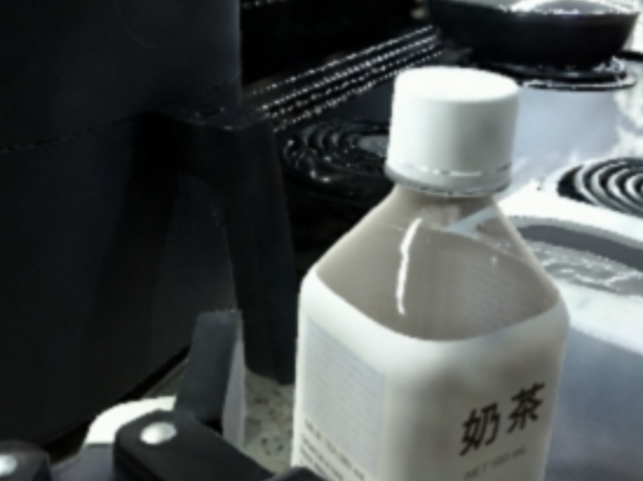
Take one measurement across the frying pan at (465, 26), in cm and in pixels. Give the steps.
Actual size ≈ 22.8 cm
Opposite edges: (432, 28), (626, 43)
Size in the image = √((626 − 432)² + (43 − 28)²) = 195 px
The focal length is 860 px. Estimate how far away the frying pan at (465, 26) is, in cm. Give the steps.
Distance = focal length × actual size ÷ size in the image = 860 × 22.8 ÷ 195 = 100.6 cm
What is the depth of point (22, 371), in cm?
36.0
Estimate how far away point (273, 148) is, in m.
0.395
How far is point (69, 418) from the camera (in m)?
0.385
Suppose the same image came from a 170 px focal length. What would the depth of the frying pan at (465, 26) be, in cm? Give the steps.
Distance = focal length × actual size ÷ size in the image = 170 × 22.8 ÷ 195 = 19.9 cm
